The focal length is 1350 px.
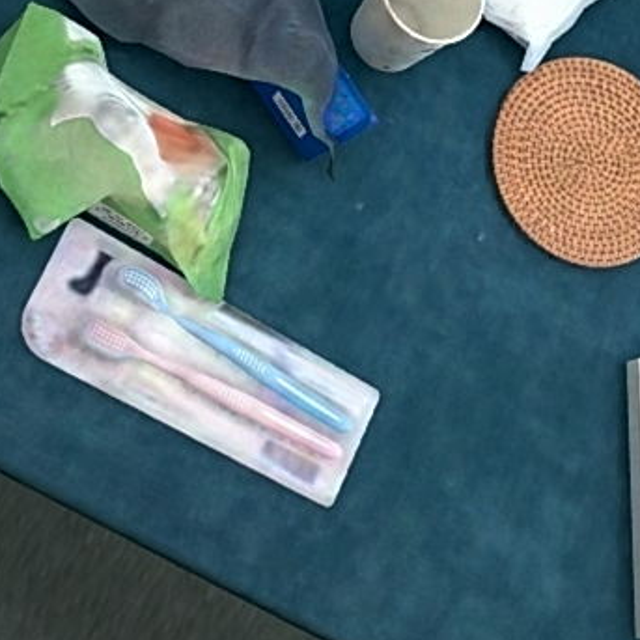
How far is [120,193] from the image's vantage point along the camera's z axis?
82.9 centimetres

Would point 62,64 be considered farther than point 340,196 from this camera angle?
No

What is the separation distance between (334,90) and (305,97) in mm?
23

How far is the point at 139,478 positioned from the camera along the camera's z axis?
33.43 inches

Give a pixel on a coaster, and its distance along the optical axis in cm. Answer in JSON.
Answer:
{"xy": [570, 176], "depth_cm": 98.0}

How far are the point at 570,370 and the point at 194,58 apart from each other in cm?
34.1

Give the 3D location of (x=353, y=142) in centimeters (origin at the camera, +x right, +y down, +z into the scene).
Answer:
(2.3, -12.3, 93.5)

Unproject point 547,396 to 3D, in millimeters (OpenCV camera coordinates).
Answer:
(159, 54, 952)

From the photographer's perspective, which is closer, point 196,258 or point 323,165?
point 196,258

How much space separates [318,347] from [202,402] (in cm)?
8.9

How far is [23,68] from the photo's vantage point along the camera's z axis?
32.22 inches

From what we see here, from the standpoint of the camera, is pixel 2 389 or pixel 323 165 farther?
pixel 323 165

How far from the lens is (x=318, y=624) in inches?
34.34

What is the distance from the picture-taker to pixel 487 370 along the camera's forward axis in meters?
0.941

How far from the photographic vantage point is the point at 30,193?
832 mm

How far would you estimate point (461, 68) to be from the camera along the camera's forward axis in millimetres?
972

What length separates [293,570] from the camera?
2.863 feet

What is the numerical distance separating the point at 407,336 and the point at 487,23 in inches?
9.58
